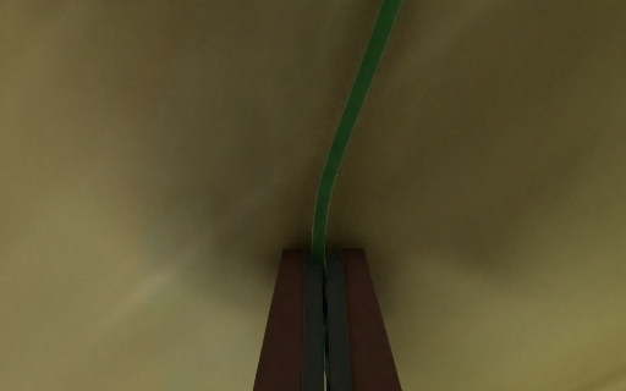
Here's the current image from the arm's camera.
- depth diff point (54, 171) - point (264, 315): -2.2 cm
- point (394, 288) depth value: 12.2 cm
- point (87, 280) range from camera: 12.0 cm
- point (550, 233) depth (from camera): 11.4 cm
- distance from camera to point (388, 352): 9.0 cm
